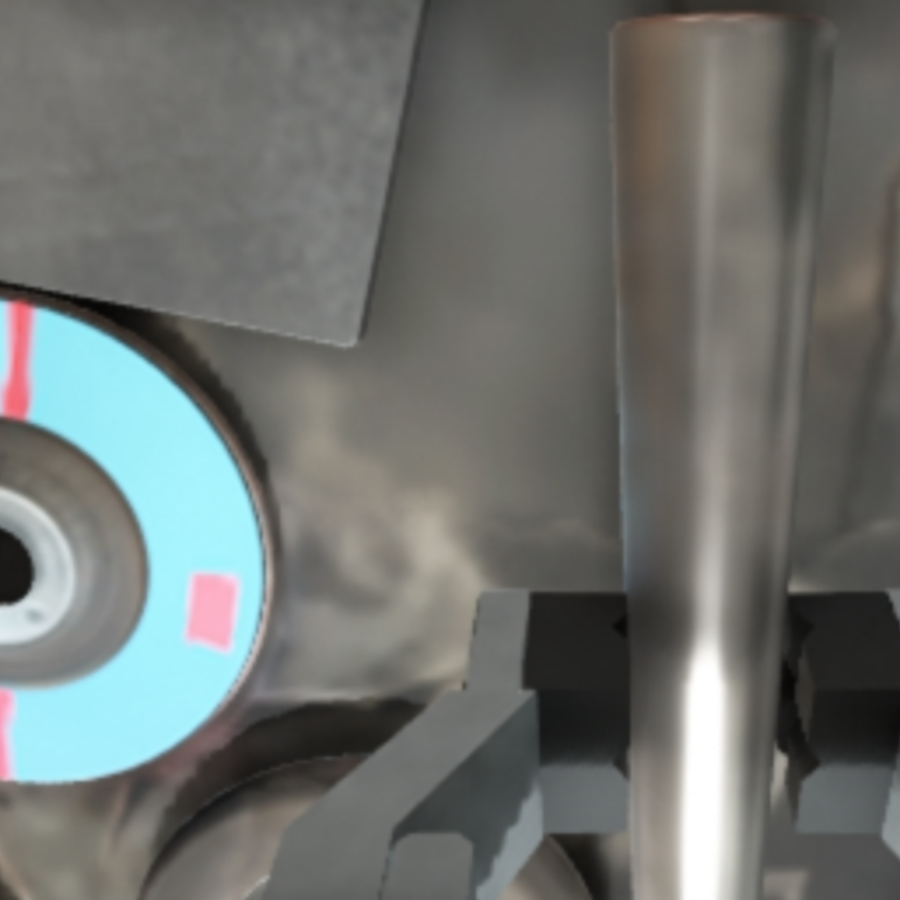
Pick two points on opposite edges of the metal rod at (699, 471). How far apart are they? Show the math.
True size ≈ 1.6 cm
Edges: (619, 471), (798, 471)
Apparent size = 798 - 619 = 179 px
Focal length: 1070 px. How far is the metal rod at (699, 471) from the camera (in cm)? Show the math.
Depth = focal length · true size / apparent size = 1070 · 1.6 / 179 = 9.6 cm
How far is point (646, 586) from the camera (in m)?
0.101
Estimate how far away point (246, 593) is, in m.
0.180
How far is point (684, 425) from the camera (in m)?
0.093
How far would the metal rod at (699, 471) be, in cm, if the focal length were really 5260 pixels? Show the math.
Depth = focal length · true size / apparent size = 5260 · 1.6 / 179 = 47.0 cm
